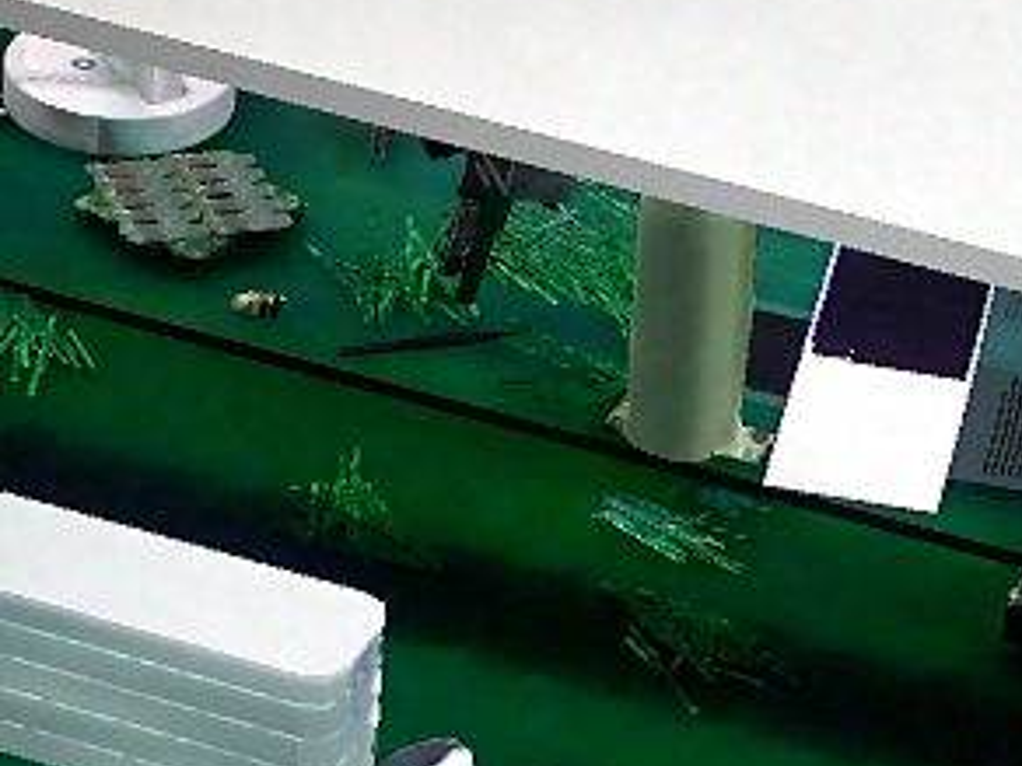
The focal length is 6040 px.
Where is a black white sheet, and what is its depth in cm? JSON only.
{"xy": [901, 445], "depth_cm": 377.2}
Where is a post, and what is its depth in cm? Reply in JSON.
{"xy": [684, 389], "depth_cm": 370.8}
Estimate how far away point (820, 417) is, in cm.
379.1
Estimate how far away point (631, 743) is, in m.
3.492
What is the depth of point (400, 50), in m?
3.212
